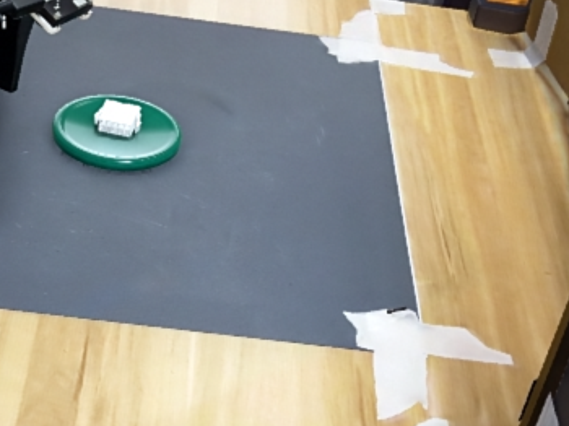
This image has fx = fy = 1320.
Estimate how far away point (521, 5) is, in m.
1.116
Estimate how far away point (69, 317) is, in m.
0.748
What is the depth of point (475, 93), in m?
1.027
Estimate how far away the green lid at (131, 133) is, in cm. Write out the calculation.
Actual span ~ 8.9 cm
Endpoints: (52, 133), (182, 133)
Apparent span = 182 - 52 = 130 px
Distance from the camera = focal length * actual span / apparent span = 1320 * 8.9 / 130 = 90.4 cm
